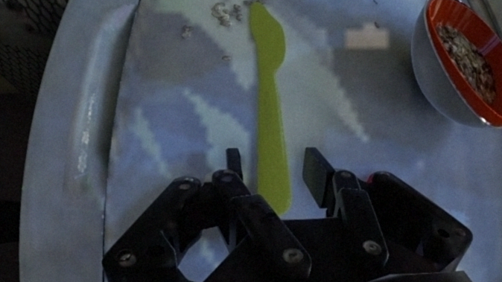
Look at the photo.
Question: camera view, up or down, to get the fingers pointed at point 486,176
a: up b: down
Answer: b: down

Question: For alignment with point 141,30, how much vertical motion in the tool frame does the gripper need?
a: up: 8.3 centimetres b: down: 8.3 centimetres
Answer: a: up: 8.3 centimetres

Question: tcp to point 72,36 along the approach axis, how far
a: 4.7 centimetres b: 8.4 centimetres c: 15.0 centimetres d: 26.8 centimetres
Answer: b: 8.4 centimetres

